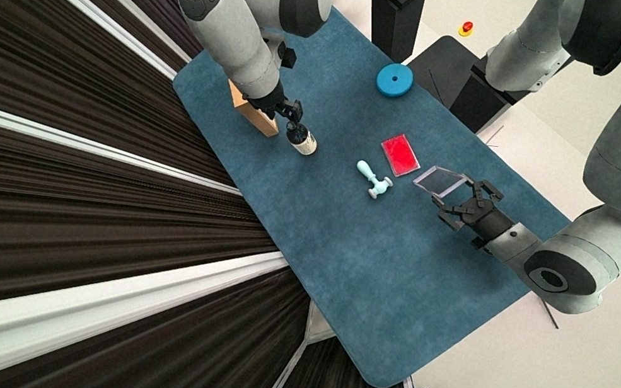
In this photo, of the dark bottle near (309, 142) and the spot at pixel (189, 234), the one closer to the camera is the spot at pixel (189, 234).
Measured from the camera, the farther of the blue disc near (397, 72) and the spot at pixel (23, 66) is the blue disc near (397, 72).
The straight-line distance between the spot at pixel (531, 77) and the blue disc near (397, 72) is 0.35 m.
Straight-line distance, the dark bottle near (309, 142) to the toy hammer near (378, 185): 0.25 m.
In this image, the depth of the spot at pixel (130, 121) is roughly 0.78 m.
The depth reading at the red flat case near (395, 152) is 0.74 m.
